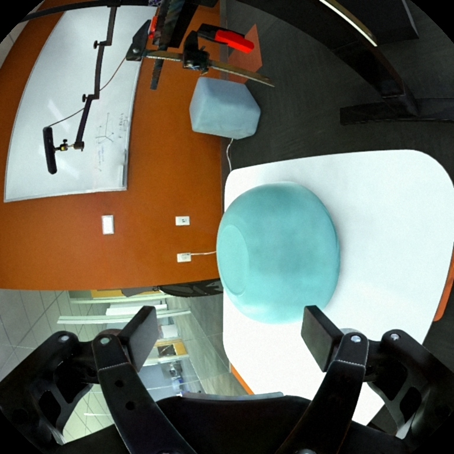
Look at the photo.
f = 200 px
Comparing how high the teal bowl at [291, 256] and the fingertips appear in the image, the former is higher.
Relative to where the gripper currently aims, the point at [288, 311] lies 5.3 cm to the right and 2.4 cm down.
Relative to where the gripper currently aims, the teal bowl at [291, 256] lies 4.9 cm to the right and 2.9 cm up.
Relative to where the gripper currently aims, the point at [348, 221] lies 10.2 cm to the right and 5.7 cm up.
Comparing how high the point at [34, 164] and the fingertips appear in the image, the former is higher.
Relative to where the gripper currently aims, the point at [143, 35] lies 13.3 cm to the left and 35.2 cm up.
